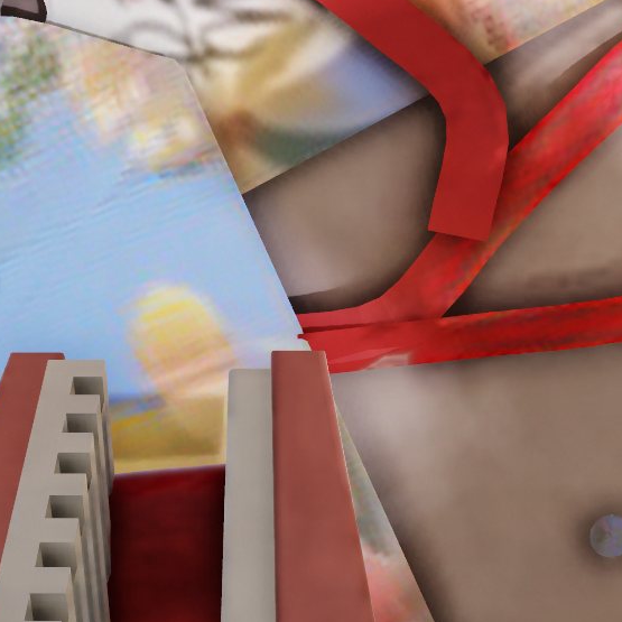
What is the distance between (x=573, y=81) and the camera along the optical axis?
0.138 m

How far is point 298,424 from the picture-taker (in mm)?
83

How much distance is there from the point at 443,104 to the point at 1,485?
7.2 cm

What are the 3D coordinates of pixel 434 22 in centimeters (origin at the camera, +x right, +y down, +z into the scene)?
(1.2, -2.9, 12.7)

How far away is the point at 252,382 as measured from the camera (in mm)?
87

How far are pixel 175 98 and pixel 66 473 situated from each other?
0.202 ft

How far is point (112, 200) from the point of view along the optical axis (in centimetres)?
13.2

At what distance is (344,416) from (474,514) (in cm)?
1.9

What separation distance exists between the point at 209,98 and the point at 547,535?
0.062 metres

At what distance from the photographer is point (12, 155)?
5.13 inches

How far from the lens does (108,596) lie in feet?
0.299

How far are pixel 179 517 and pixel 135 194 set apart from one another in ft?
0.166

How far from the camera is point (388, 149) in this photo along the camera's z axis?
138mm

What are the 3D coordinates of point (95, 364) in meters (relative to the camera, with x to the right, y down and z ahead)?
(-0.015, 0.004, 0.087)

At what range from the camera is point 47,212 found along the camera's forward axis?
0.131 meters

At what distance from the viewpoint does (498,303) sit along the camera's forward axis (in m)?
0.141

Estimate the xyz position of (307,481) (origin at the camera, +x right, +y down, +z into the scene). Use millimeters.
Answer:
(0, 11, 78)
